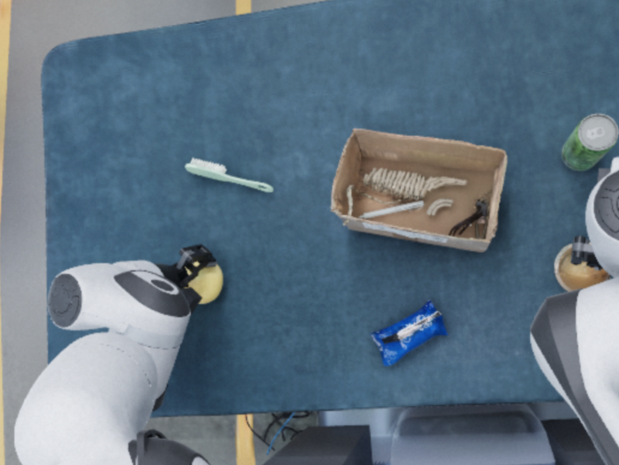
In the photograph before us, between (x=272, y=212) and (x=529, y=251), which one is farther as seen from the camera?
(x=272, y=212)

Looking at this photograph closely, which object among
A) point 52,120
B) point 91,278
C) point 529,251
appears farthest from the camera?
point 52,120

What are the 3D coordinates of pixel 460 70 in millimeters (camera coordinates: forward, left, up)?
(1205, -255, 275)

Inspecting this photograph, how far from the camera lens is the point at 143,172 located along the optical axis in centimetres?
129.4

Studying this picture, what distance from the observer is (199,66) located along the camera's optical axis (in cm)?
129.6

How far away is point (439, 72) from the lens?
3.973 ft

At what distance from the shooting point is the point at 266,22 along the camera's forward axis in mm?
1280

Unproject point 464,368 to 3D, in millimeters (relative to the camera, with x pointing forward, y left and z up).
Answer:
(1153, -249, -217)

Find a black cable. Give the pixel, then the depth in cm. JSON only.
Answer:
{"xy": [481, 219], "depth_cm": 115.3}

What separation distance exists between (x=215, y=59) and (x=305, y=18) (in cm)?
18.0

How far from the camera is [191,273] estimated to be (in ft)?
3.846

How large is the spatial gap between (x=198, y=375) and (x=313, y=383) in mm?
204

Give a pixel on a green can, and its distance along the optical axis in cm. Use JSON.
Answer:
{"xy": [588, 135], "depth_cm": 101.6}

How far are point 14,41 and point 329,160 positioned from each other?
1486 millimetres

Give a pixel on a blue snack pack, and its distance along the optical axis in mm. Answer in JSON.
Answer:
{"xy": [395, 334], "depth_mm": 1139}

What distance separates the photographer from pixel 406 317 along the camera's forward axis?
114.9 cm

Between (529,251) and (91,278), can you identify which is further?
(529,251)

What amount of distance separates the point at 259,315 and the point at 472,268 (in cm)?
36.5

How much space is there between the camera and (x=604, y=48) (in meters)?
1.165

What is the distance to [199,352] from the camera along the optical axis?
123.8 centimetres
